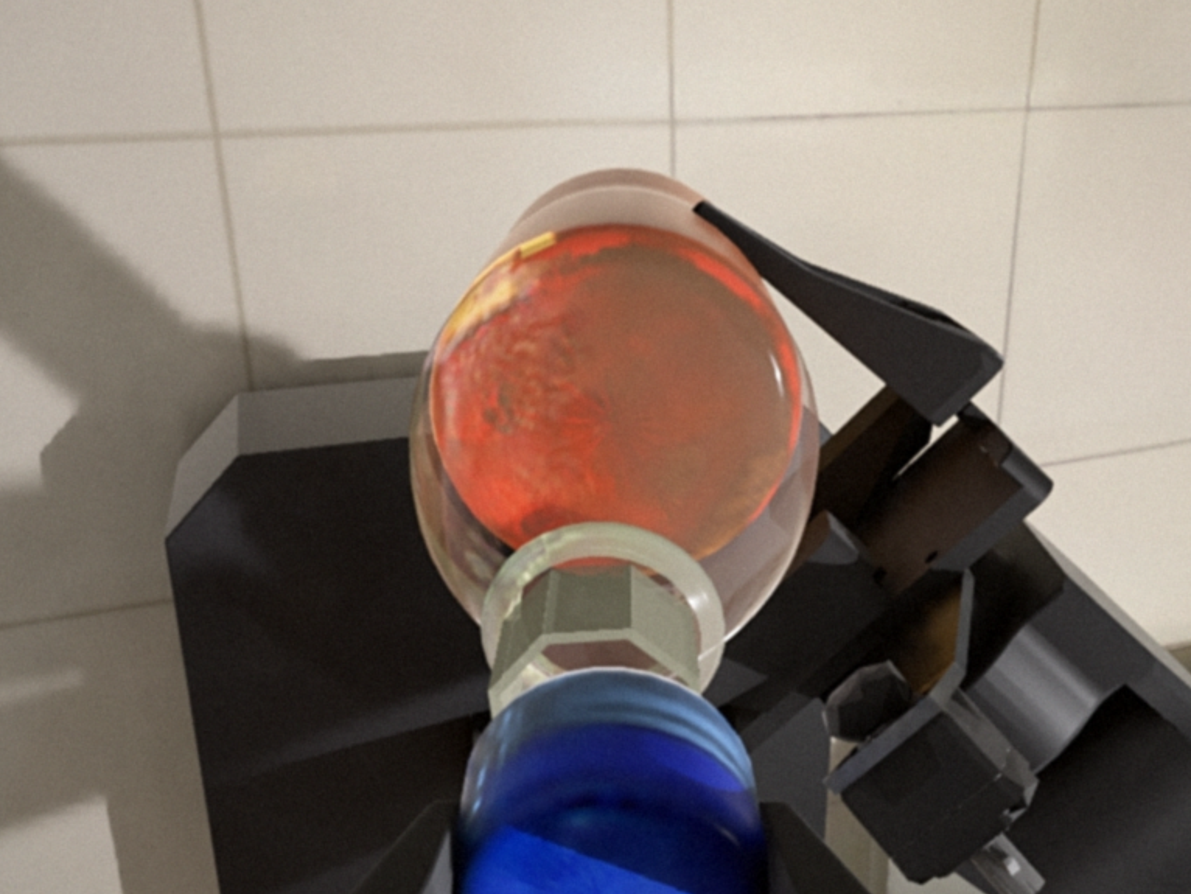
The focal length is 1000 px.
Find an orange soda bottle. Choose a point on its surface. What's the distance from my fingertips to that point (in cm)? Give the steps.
Where the fingertips would meet: pixel (608, 847), depth ≈ 10.6 cm
Orange soda bottle: pixel (684, 492), depth ≈ 14.3 cm
Forward = object depth − fingertip depth = 14.3 − 10.6 = 3.7 cm
Right of the fingertips ≈ 1.2 cm
Down from the fingertips ≈ -3.6 cm
Total distance = √(forward² + right² + down²) = √(3.7² + 1.2² + (-3.6)²) = 5.3 cm
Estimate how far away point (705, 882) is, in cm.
9.4
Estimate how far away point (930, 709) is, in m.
0.17
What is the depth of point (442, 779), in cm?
90.6
